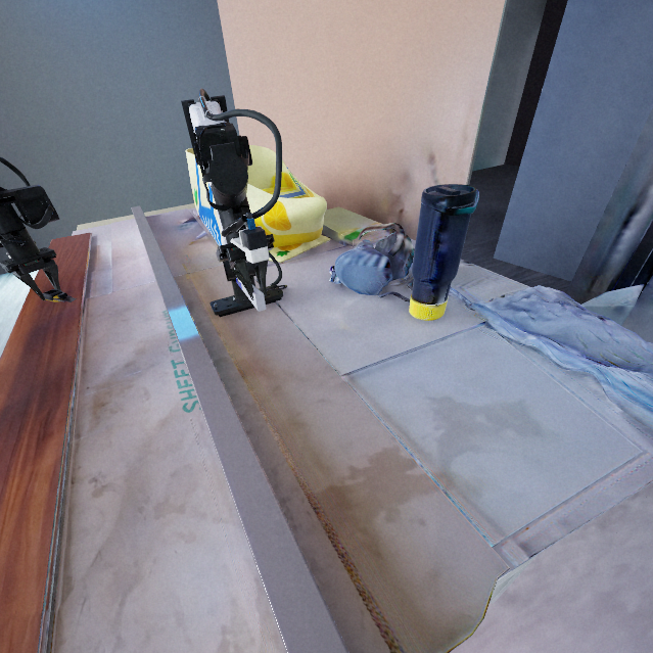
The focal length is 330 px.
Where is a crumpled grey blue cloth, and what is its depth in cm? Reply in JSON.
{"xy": [613, 362], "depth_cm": 61.2}
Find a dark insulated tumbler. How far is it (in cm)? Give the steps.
Position in the image: (439, 244)
Endpoints: (420, 319), (444, 214)
Span in pixels = √((444 − 420)² + (319 − 214)²) = 108 px
Real span ≈ 22.8 cm
Distance = focal length × real span ÷ span in pixels = 330 × 22.8 ÷ 108 = 69.7 cm
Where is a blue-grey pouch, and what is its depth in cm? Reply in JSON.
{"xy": [366, 277], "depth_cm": 86.2}
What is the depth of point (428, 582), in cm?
37.3
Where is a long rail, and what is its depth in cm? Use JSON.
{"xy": [306, 620], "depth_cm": 31.4}
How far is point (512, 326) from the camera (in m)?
0.725
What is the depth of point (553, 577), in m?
1.090
